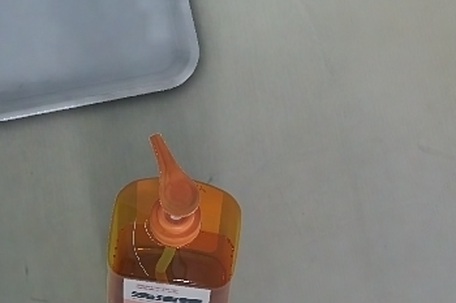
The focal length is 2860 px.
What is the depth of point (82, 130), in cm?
223.2
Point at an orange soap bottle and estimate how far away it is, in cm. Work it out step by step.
Pixel: (160, 246)
Endpoints: (112, 218), (241, 218)
Span in the image = 241 - 112 = 129 px
Actual span ~ 9.1 cm
Distance from the camera = focal length * actual span / span in the image = 2860 * 9.1 / 129 = 201.8 cm
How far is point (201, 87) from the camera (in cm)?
225.3
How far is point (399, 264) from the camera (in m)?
2.22
